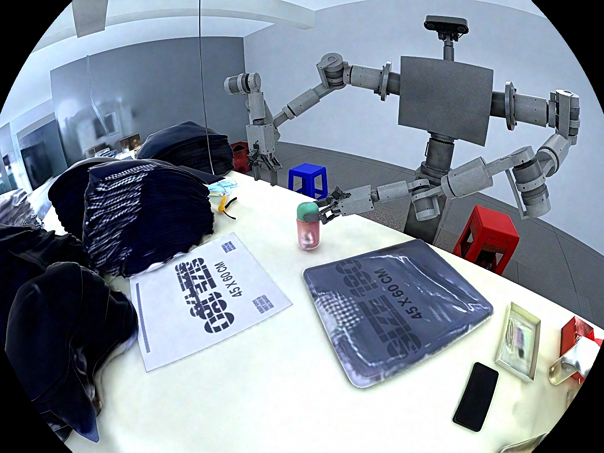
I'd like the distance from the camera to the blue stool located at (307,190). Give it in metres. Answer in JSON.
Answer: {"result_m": 2.397}
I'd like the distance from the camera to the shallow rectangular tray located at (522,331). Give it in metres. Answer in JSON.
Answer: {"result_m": 0.370}
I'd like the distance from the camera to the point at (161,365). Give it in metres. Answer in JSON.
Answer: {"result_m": 0.391}
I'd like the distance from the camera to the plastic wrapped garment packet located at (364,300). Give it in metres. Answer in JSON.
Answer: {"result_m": 0.530}
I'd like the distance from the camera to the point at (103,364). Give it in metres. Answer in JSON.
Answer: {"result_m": 0.344}
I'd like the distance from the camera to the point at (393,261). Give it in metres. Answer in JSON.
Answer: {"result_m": 0.644}
